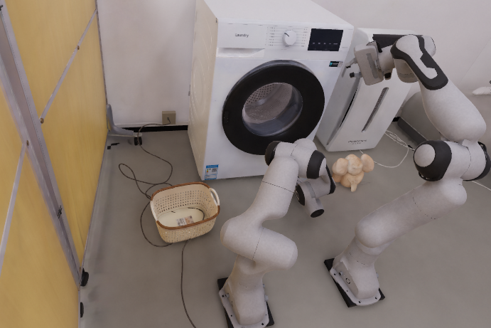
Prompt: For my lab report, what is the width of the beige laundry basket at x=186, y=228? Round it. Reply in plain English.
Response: That'd be about 1 ft.

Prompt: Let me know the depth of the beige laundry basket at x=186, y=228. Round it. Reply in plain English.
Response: About 4 ft.

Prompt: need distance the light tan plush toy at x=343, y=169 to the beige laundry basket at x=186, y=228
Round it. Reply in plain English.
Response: It's about 3 ft.

